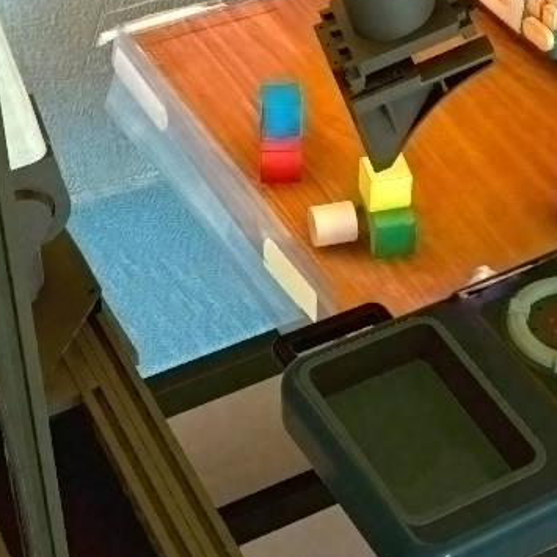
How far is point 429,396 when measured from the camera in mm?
1019

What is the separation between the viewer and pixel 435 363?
3.384 ft

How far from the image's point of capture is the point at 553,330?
3.332ft

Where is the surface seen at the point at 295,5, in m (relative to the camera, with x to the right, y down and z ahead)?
(0.015, -0.234, 1.358)

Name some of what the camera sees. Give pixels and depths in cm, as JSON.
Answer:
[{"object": "blue cube", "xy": [283, 124], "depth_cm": 116.7}, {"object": "cream cylinder", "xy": [342, 228], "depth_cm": 112.1}, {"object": "green arch", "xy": [394, 240], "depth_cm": 111.7}, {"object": "toy stove", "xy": [477, 480], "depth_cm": 97.2}]

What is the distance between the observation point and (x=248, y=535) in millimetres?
1794

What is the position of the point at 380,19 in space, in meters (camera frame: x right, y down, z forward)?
(0.063, -0.161, 0.987)

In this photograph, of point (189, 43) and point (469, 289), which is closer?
point (469, 289)

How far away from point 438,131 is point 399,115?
201 mm

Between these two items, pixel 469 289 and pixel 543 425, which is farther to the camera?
pixel 469 289

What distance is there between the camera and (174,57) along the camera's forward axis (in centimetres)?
130.4

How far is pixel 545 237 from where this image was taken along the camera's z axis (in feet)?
3.752

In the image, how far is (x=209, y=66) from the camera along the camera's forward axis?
1295 mm

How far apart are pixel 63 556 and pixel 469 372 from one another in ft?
0.921

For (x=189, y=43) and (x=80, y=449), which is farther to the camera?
(x=189, y=43)

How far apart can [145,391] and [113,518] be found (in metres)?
0.082

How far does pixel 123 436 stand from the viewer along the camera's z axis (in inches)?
39.64

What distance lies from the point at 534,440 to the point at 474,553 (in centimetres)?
8.5
